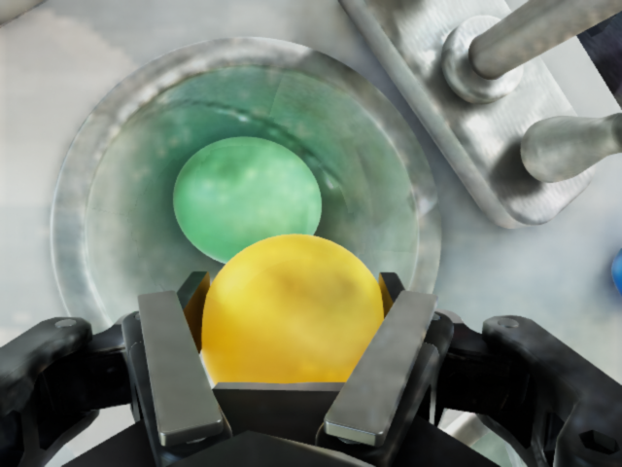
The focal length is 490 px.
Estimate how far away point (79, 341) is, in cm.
11.8
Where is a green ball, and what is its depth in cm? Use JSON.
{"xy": [246, 188], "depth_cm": 21.0}
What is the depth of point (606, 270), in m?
0.25
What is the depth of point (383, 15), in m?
0.21
